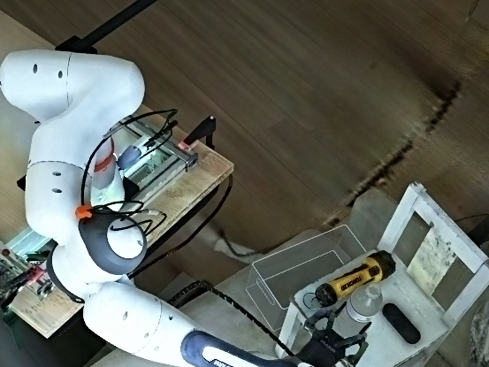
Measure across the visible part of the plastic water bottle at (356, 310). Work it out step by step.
Actual size ~ 6.1 cm
Edges: (346, 303), (370, 320)
Size in the image = sqrt((370 - 346)**2 + (320 - 303)**2) = 29 px
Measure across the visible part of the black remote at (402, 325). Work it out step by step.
Actual size ~ 11.2 cm
Edges: (385, 305), (417, 342)
Size in the image = sqrt((417 - 385)**2 + (342 - 305)**2) = 49 px
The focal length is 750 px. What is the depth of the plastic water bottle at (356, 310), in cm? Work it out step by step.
Distance = focal length * actual size / size in the image = 750 * 6.1 / 29 = 157.8 cm
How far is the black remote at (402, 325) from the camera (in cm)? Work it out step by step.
Distance = focal length * actual size / size in the image = 750 * 11.2 / 49 = 171.4 cm
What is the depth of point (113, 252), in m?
1.219
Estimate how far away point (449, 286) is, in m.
1.912
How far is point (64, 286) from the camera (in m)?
1.324
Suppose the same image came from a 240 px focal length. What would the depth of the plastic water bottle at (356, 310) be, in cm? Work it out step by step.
Distance = focal length * actual size / size in the image = 240 * 6.1 / 29 = 50.5 cm
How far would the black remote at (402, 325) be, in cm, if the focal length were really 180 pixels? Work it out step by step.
Distance = focal length * actual size / size in the image = 180 * 11.2 / 49 = 41.1 cm
